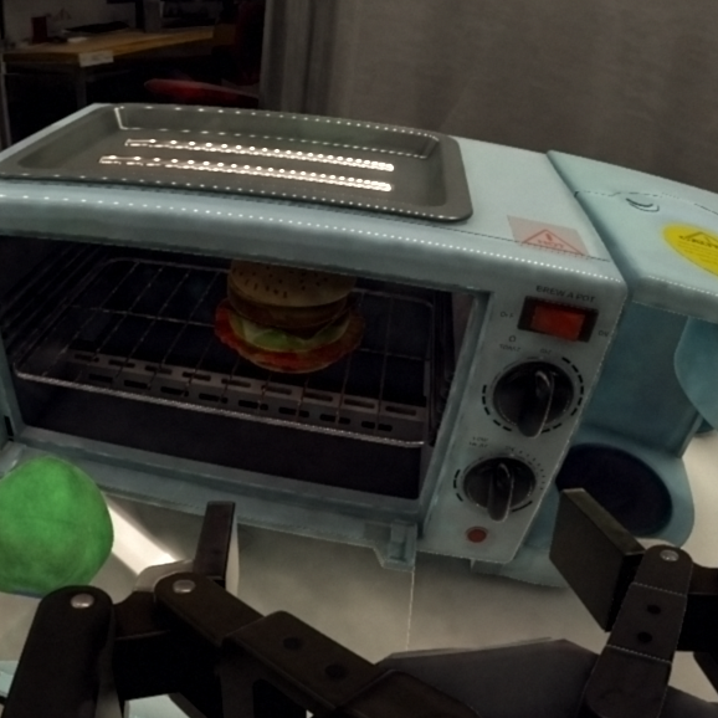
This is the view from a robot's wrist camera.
Query: Tell me if the pear plushie at [6, 534] is nearer to the camera than 400 mm.
Result: yes
Query: The pear plushie at [6, 534] and the gray metal tray at [252, 152]: distance?
Result: Looks like 237 mm.
Query: how far away is the surface at [242, 338] from the camera in this shot
Result: I'd estimate 332 mm.
